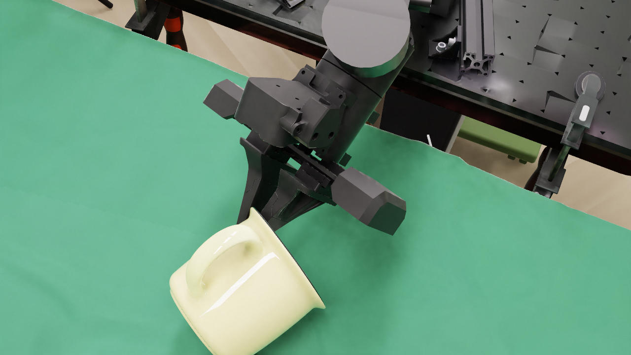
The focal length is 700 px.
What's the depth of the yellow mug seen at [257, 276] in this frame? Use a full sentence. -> Measured from the camera, the yellow mug seen at [257, 276] is 49.8cm away.
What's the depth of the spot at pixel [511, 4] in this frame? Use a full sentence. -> Measured from the camera, the spot at pixel [511, 4] is 79.4cm away.
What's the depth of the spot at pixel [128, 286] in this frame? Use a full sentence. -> Measured from the camera, the spot at pixel [128, 286] is 60.1cm away.
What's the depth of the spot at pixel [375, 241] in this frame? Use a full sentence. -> Measured from the camera, the spot at pixel [375, 241] is 63.8cm away.
